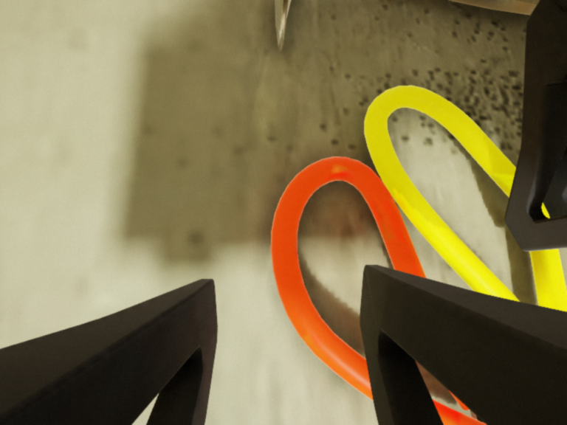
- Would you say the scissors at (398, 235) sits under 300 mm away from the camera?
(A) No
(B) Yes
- B
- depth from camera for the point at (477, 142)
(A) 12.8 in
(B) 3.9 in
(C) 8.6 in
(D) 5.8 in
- D
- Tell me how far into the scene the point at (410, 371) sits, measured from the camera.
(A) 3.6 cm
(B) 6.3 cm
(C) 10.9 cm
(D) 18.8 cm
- B
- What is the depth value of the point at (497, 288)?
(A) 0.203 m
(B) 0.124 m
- B
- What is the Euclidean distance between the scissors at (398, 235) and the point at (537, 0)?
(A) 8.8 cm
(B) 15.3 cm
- B
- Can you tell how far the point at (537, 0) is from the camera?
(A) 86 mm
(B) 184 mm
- B
